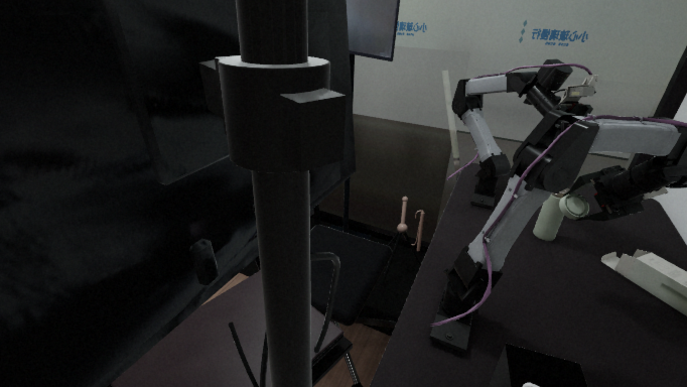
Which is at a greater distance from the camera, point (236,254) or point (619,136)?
Point (619,136).
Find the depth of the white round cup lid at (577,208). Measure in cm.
84 cm.
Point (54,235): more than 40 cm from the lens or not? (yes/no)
No.
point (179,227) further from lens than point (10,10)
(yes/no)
Yes.
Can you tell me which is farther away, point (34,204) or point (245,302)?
Point (245,302).
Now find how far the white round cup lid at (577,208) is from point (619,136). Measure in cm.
28 cm.
